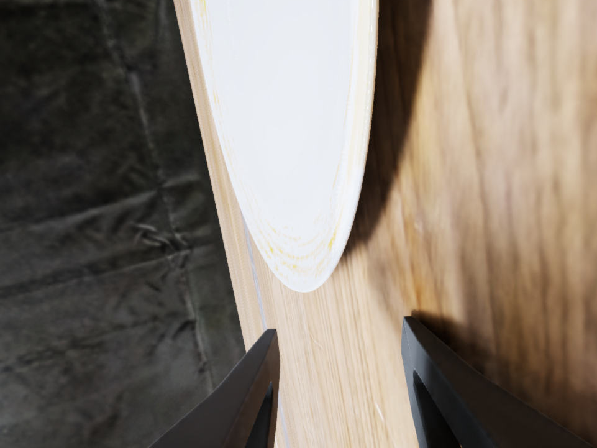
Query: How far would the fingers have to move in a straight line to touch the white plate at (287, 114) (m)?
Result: approximately 0.10 metres
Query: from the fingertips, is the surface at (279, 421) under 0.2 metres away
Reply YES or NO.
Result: NO
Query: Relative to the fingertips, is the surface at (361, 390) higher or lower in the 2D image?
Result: lower
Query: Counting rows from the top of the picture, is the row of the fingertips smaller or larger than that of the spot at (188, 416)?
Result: smaller
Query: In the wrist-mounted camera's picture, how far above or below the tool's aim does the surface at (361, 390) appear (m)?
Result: 0.06 metres down
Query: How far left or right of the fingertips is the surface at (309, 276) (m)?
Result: 0.01 metres to the left
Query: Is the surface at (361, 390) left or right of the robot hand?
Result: right
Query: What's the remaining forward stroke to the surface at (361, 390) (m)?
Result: approximately 0.03 metres
